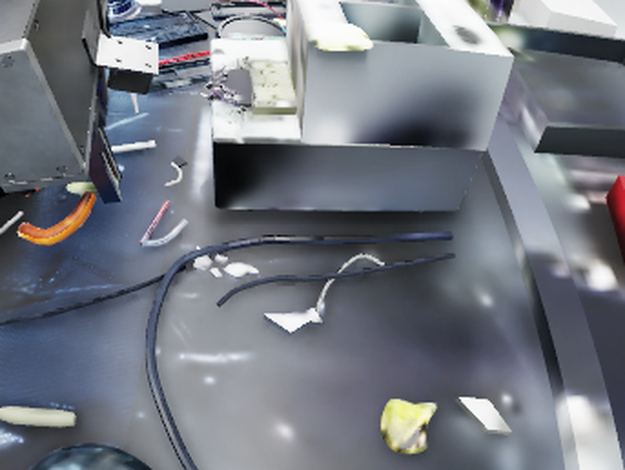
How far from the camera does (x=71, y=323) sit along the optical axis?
32.4 cm

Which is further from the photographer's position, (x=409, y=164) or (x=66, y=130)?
(x=409, y=164)

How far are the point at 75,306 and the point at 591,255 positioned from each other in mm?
437

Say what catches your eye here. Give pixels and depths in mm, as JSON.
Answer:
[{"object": "curved orange tube", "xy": [61, 228], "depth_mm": 307}, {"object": "grey box", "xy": [399, 70], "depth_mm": 316}]

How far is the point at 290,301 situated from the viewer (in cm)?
36.6

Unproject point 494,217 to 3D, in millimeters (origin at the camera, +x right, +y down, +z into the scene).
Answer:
(166, -12, 450)

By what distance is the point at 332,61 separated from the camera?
30.6cm

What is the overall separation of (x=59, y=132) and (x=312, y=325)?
225 millimetres

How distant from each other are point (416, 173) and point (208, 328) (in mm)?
189

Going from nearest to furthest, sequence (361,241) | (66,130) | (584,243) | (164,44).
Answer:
(66,130) < (361,241) < (584,243) < (164,44)

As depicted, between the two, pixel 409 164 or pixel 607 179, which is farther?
pixel 607 179

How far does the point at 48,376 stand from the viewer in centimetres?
29.6

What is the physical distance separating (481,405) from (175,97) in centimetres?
40.2

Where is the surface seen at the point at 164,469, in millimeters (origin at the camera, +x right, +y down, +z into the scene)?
(-79, 141, 276)

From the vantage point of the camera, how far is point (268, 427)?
1.000ft

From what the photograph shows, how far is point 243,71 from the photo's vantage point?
38.7cm

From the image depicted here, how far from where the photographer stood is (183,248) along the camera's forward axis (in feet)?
1.25

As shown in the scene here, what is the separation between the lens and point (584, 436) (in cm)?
31.5
